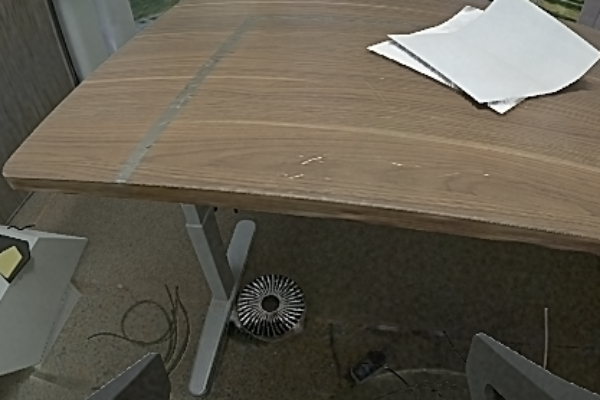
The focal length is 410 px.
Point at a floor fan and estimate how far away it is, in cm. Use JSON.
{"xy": [262, 312], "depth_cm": 118.4}
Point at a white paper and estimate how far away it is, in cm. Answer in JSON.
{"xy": [511, 26], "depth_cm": 56.9}
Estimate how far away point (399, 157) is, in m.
0.400
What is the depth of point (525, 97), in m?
0.489
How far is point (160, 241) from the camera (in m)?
1.455
